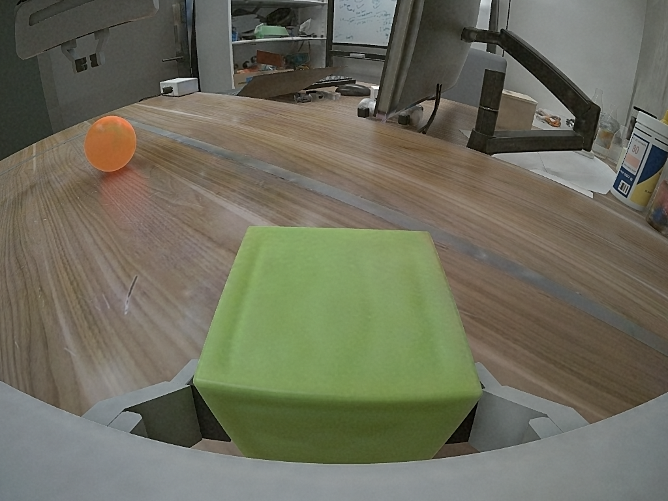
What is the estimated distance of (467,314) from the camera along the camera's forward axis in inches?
7.41

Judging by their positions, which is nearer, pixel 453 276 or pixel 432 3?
pixel 453 276

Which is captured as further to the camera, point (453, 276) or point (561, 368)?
point (453, 276)

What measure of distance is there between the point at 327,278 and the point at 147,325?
0.15 m

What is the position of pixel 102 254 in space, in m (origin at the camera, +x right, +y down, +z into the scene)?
(-0.199, 0.003, 0.226)

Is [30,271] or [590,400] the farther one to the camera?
[30,271]

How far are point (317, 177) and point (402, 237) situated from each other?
256mm

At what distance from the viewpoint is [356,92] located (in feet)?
3.15

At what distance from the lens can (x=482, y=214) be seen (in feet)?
0.94

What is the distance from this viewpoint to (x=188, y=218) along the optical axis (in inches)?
10.60

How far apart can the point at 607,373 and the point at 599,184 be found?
60.7 centimetres

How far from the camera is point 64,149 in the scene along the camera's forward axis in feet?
1.61

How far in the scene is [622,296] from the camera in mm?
196

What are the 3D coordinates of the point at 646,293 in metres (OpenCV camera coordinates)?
(0.290, 0.040, 0.196)

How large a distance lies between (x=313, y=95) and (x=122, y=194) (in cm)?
81.6

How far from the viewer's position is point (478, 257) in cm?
23.4

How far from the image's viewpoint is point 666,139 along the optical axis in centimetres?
37.2
